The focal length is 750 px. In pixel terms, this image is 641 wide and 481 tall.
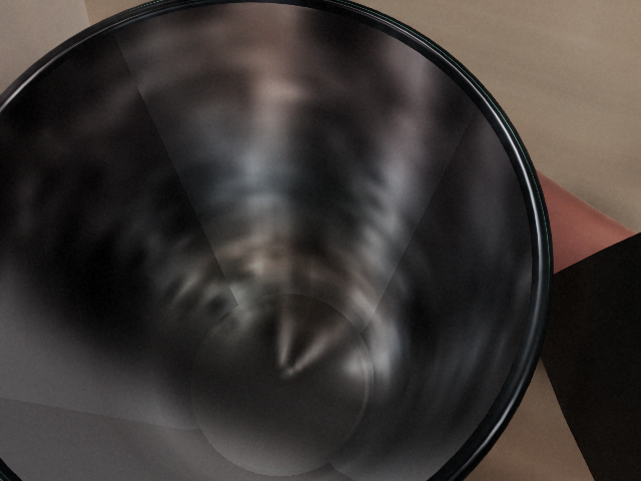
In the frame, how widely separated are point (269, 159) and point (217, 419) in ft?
0.187

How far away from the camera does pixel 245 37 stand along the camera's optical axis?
0.329 ft

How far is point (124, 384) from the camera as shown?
12.2 centimetres

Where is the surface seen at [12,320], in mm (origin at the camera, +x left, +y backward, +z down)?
(39, -94, 10)

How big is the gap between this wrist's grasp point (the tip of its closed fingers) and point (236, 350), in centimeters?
5.7

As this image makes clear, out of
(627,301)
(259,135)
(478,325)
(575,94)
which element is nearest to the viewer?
(627,301)

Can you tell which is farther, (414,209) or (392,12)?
(392,12)

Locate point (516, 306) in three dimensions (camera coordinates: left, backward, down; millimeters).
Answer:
(-22, -83, 7)

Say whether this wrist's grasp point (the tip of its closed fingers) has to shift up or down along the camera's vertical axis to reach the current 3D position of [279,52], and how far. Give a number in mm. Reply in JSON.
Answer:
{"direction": "up", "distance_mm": 35}

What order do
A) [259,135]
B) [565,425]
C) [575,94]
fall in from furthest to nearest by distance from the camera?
[575,94], [565,425], [259,135]

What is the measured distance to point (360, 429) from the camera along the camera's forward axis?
147 mm

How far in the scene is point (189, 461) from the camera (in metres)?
0.128

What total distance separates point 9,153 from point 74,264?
2.3 cm

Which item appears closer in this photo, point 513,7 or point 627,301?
point 627,301

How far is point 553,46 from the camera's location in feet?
0.609

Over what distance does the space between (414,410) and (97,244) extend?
5.4 cm

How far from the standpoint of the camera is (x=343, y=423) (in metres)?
0.148

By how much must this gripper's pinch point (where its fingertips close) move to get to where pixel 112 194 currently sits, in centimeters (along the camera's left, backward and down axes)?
(2.4, -1.3, -1.6)

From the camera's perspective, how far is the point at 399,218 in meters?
0.118

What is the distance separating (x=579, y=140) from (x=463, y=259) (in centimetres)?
8.7

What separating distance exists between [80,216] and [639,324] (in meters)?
0.076

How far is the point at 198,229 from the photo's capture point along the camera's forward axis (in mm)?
133

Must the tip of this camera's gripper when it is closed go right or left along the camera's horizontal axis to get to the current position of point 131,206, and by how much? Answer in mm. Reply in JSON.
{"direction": "left", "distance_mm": 22}

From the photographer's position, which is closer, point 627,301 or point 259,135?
point 627,301

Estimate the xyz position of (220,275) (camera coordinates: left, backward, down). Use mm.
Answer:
(20, -147, 7)

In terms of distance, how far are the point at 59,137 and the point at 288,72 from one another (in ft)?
0.106

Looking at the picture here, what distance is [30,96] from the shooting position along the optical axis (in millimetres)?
91
